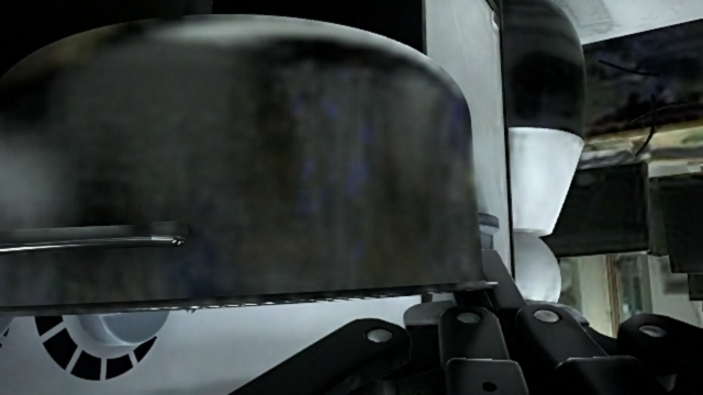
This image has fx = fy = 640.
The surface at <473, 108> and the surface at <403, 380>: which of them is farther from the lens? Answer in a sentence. The surface at <473, 108> is farther.
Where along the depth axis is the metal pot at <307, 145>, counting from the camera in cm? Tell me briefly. Estimated at 10.8 cm.
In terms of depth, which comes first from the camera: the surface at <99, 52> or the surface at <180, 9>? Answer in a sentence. The surface at <99, 52> is closer.
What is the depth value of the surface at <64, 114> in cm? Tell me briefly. Roughly 10.9 cm.
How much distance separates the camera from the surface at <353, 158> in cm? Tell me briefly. Estimated at 11.1 cm.
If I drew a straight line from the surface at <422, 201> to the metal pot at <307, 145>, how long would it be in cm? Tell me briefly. Approximately 2.5 cm.
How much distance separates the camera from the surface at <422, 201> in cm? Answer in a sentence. I'd say 11.9 cm.
